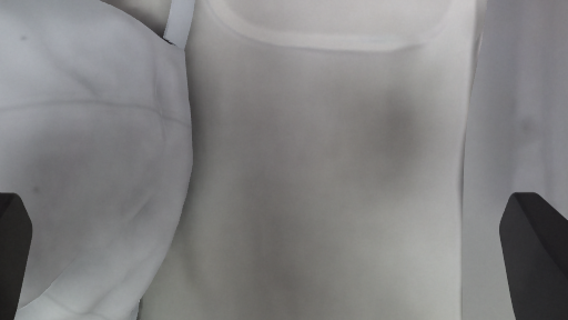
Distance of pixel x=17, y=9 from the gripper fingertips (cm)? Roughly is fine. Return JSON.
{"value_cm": 18}

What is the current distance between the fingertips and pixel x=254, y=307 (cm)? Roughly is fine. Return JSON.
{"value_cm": 22}

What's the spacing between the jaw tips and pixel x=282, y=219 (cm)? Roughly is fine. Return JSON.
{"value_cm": 22}

